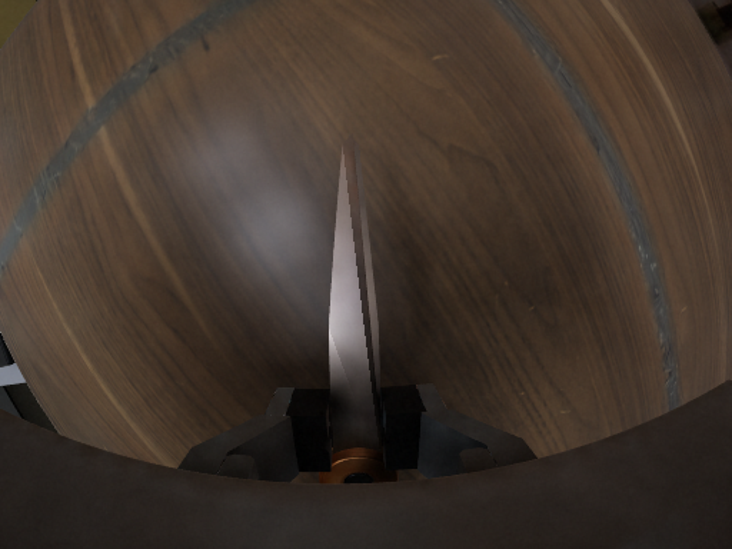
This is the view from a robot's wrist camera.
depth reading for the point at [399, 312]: 16.0cm
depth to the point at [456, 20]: 13.6cm
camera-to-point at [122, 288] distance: 15.4cm
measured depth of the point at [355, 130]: 14.6cm
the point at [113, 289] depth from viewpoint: 15.4cm
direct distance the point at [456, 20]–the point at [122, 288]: 24.3cm
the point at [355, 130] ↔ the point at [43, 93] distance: 24.5cm
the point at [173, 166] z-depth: 14.5cm
